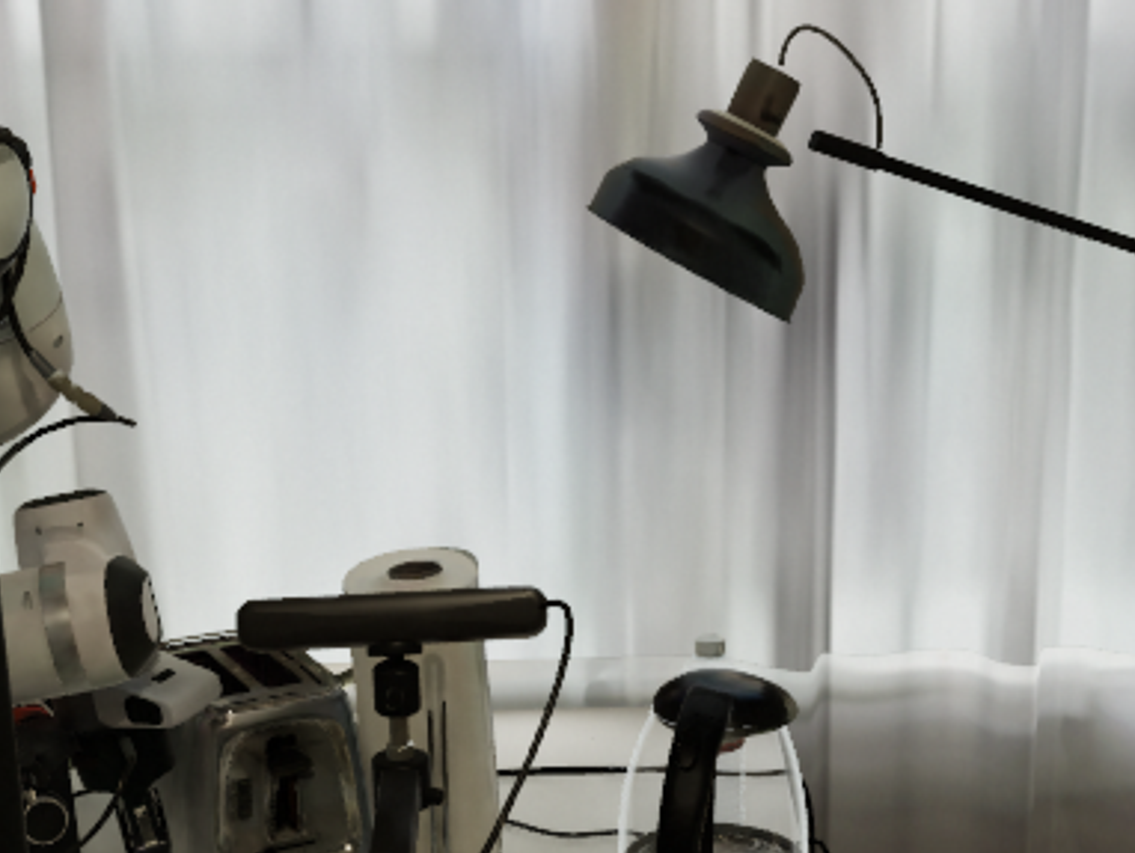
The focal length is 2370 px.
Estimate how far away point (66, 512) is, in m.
1.732
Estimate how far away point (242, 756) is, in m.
2.015
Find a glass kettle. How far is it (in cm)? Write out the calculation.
Position in the image: (744, 783)
Edge pixels: (621, 803), (805, 803)
Size in the image = 805 - 621 = 184 px
True size ≈ 15.3 cm
Depth = focal length · true size / size in the image = 2370 · 15.3 / 184 = 197.1 cm
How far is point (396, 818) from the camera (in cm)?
128.2
